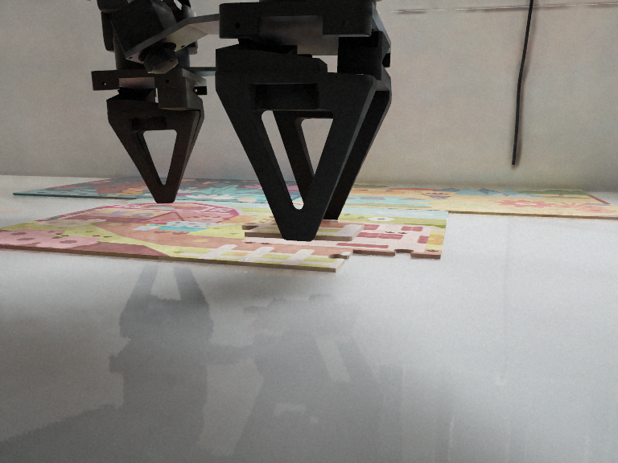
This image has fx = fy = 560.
The spot at 273,303 further away than the spot at 194,127? (Y/N)
=> N
The spot at 118,408 further away than the spot at 111,456? (Y/N)
=> Y
The spot at 342,284 further away than the spot at 169,99? (Y/N)
=> N
what is distance of the spot at 550,351 to the camera
(Unit: centimeters)
=> Roughly 19.1 cm.
how far away is the spot at 169,99 from the spot at 111,456
(Unit: centimeters)
=> Close to 31.3 cm.
